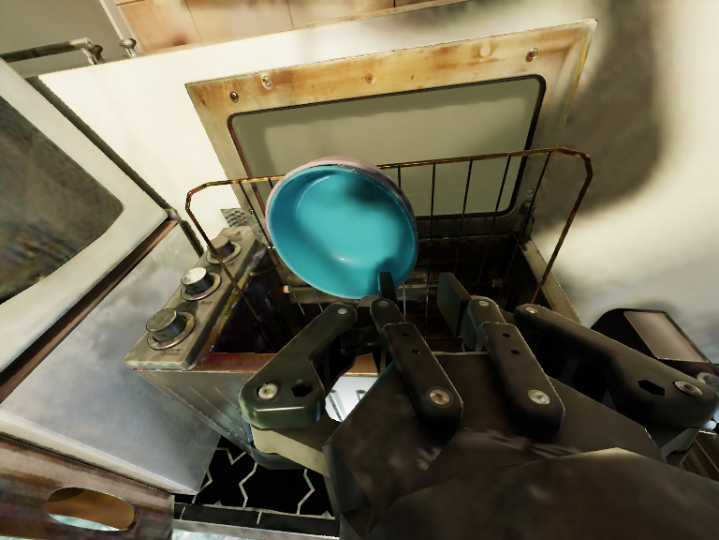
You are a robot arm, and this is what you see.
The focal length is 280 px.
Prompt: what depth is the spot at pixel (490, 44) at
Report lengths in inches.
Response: Depth: 9 inches.

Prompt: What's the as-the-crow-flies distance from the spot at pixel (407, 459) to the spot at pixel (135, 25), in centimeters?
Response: ~159 centimeters

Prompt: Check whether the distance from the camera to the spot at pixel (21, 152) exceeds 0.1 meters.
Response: Yes.

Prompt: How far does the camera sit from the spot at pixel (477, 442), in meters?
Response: Looks like 0.07 meters.

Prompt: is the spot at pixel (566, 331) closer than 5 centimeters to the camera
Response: No.

